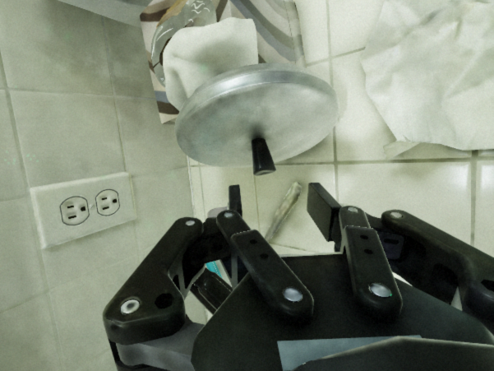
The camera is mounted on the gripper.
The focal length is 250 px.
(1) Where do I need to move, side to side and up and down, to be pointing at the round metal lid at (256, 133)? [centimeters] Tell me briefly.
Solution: Approximately 0 cm to the left and 3 cm up.
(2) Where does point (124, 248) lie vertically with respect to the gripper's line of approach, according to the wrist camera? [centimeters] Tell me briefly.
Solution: 15 cm down in the wrist view.
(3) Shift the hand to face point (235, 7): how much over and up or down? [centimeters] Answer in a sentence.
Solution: 2 cm to the left and 12 cm up should do it.
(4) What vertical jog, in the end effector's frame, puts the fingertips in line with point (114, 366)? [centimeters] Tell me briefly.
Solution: 29 cm down in the tool frame.
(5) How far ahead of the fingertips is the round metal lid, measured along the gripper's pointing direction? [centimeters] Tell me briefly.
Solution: That'd be 7 cm.
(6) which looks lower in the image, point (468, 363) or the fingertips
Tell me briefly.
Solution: In the image, point (468, 363) appears lower than the fingertips.
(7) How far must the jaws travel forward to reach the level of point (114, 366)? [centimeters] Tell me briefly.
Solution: Approx. 7 cm.
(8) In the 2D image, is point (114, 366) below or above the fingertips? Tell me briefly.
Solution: In the 2D image, point (114, 366) is below the fingertips.
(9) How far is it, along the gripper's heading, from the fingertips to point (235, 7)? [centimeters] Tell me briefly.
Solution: Looks like 6 cm.
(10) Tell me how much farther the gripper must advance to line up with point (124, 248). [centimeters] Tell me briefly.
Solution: Around 14 cm to go.
